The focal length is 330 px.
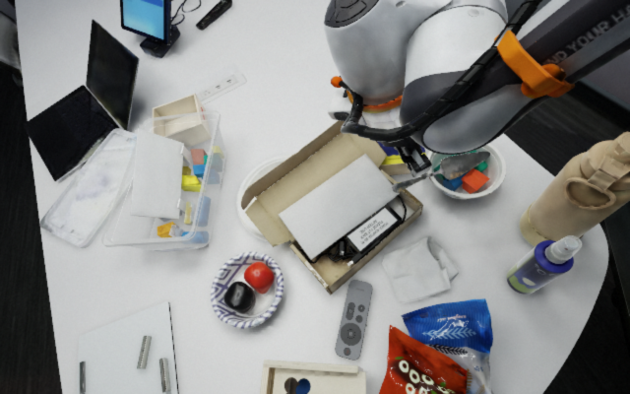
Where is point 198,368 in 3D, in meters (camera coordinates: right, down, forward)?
(-0.224, 0.330, 0.629)

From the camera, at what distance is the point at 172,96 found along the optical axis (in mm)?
1046

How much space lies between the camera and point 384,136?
0.951 feet

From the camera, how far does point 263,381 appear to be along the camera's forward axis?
18.50 inches

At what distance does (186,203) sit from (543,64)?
0.758 m

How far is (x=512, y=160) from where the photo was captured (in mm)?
727

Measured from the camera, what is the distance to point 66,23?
4.646 feet

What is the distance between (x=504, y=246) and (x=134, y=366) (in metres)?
0.766

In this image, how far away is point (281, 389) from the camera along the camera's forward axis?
1.547ft

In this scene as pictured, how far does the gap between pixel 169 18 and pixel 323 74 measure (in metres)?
0.543

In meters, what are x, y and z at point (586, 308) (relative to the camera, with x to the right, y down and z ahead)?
(0.469, 0.193, 0.565)

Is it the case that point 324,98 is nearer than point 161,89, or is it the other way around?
point 324,98

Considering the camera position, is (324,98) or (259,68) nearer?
(324,98)

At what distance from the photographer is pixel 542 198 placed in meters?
0.559

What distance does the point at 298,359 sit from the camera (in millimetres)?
606

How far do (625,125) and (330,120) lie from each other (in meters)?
1.606

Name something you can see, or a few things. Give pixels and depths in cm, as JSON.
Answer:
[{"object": "black laptop", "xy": [114, 81], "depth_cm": 99.6}, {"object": "spray bottle", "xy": [530, 267], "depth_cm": 51.5}, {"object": "metal serving utensil", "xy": [464, 163], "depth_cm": 68.4}, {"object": "screen", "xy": [136, 17], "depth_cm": 112.3}]

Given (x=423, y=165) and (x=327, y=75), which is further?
(x=327, y=75)
